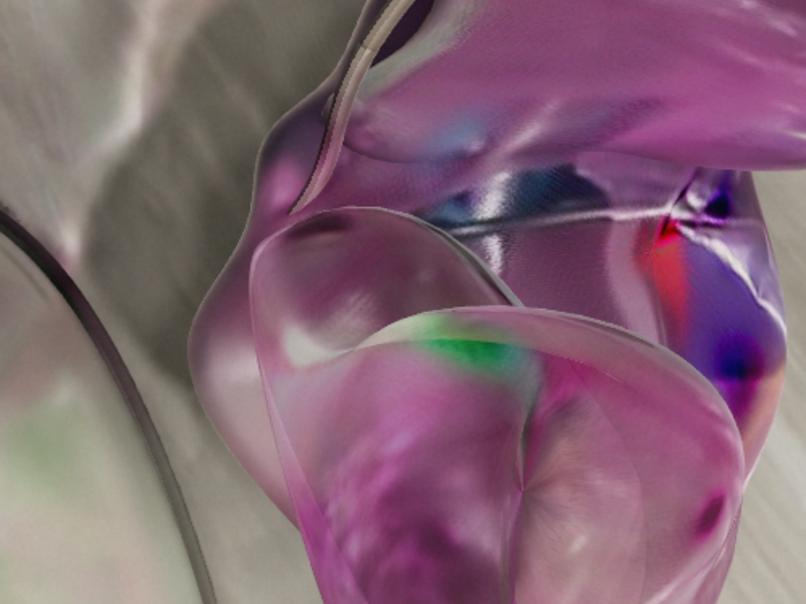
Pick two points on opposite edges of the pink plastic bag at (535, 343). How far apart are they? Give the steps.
Actual span ~ 17.2 cm
Opposite edges: (245, 226), (767, 437)
Apparent span = sqrt((767 - 245)**2 + (437 - 226)**2) = 563 px
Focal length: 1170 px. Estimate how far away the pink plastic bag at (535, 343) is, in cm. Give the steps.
Depth = focal length * actual span / apparent span = 1170 * 17.2 / 563 = 35.7 cm
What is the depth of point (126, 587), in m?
0.364
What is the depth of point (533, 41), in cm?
33.6
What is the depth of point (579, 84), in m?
0.330
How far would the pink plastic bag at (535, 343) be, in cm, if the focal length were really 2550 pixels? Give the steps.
Depth = focal length * actual span / apparent span = 2550 * 17.2 / 563 = 77.9 cm
